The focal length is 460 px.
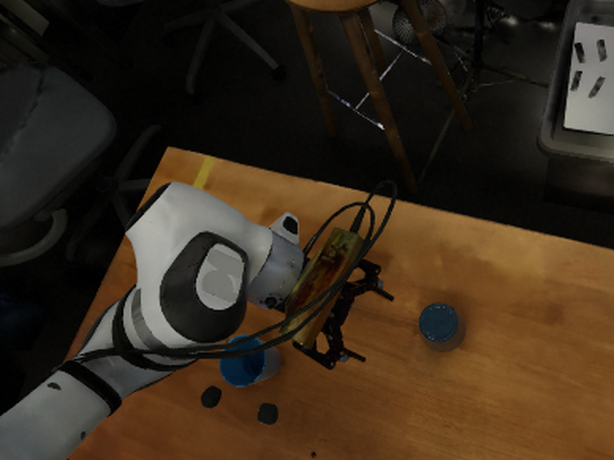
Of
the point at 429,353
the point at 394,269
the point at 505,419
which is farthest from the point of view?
the point at 394,269

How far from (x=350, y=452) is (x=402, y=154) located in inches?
37.66

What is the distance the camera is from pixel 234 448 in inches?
31.03

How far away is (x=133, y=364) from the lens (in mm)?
464

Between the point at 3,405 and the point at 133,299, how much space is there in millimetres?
1775

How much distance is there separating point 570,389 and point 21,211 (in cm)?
141.7

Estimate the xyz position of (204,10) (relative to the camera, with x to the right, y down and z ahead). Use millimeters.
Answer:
(-398, -905, 1955)

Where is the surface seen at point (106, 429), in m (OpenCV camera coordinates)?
(-0.335, 0.346, 0.879)

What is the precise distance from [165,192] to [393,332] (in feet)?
1.447

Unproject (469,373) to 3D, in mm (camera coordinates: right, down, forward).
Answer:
(258, 226, 690)

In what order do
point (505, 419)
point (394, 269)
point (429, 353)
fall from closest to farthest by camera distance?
point (505, 419)
point (429, 353)
point (394, 269)

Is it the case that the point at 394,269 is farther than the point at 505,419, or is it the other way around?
the point at 394,269

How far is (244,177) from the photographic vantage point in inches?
37.21

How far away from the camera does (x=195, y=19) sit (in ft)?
6.681

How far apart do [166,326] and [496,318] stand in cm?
50.5

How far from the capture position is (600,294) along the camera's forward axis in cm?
65.2

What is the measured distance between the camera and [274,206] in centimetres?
90.2

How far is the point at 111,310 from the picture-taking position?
19.95 inches

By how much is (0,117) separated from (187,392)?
1.155 metres

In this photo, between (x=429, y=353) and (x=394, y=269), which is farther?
(x=394, y=269)

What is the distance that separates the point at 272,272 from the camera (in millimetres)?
528

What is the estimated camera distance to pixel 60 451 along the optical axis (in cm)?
42.4
